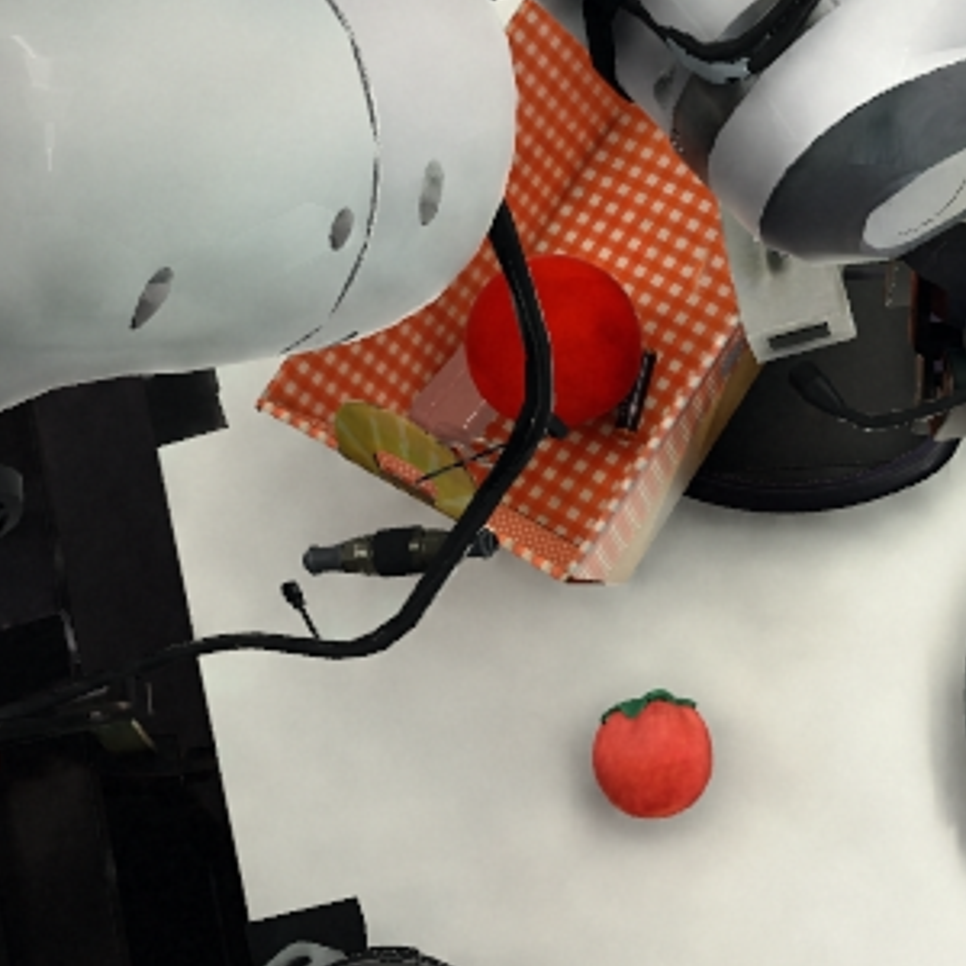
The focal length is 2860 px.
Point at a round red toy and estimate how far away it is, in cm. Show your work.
Location: (648, 777)
Edge pixels: (652, 692), (652, 817)
Apparent size = 817 - 692 = 125 px
True size: about 5.5 cm
Depth = focal length * true size / apparent size = 2860 * 5.5 / 125 = 125.8 cm
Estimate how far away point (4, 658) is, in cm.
129.2
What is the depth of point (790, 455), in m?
1.34
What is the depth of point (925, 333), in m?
1.11
